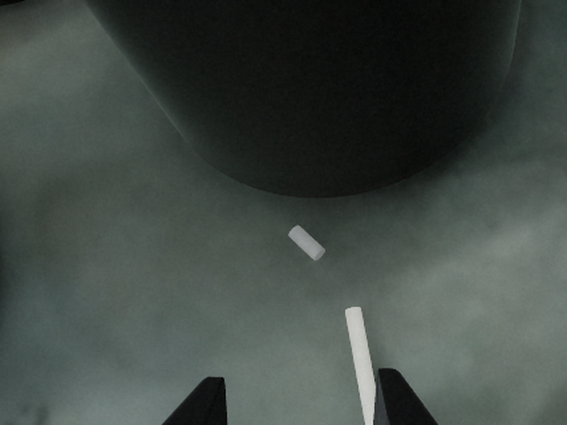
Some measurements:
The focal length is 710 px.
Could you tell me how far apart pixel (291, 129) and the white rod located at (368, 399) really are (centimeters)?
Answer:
6
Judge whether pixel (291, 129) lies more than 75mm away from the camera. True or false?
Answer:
True
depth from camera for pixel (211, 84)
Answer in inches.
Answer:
5
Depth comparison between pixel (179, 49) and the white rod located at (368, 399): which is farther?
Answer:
white rod located at (368, 399)
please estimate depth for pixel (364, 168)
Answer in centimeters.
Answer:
16
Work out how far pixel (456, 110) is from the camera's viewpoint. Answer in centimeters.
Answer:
15
